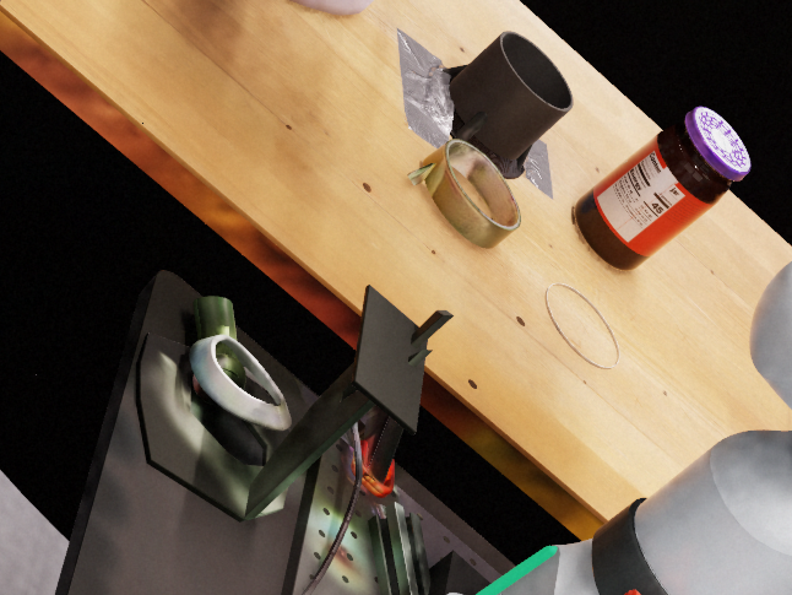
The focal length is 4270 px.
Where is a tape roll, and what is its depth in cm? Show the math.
Pixel: (473, 157)
Edges: (433, 152), (509, 234)
Apparent span = √((509 − 433)² + (234 − 152)²) = 112 px
True span ≈ 8.4 cm
Depth = focal length × true span ÷ apparent span = 4270 × 8.4 ÷ 112 = 320.2 cm
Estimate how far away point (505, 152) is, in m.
3.295
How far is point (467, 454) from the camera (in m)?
4.122
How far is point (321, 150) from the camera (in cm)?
310.3
